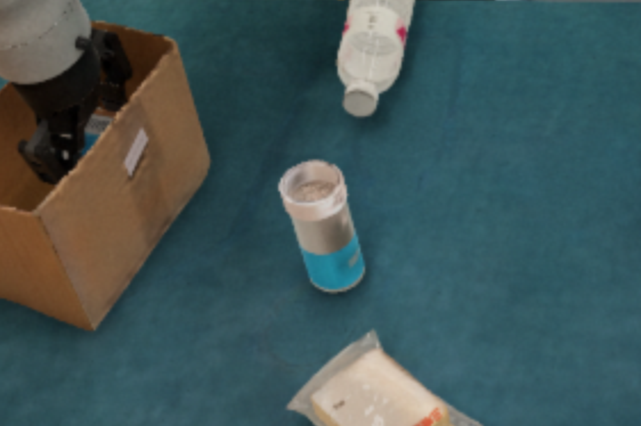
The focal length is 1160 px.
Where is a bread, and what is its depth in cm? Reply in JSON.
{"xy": [350, 413], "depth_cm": 81.3}
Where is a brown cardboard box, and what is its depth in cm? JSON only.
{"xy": [35, 258], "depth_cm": 94.7}
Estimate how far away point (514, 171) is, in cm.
102.9
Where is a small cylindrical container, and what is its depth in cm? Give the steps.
Pixel: (329, 247)
Endpoints: (303, 256), (357, 241)
Span in the image = sqrt((357 - 303)^2 + (256 - 241)^2) = 56 px
True span ≈ 4.6 cm
Distance = focal length * true span / span in the image = 1160 * 4.6 / 56 = 95.3 cm
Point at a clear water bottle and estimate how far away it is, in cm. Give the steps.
Pixel: (366, 35)
Endpoints: (347, 12), (407, 26)
Span in the image = sqrt((407 - 347)^2 + (26 - 12)^2) = 62 px
True span ≈ 6.2 cm
Distance = focal length * true span / span in the image = 1160 * 6.2 / 62 = 116.0 cm
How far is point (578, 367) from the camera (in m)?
0.867
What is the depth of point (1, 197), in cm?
105.1
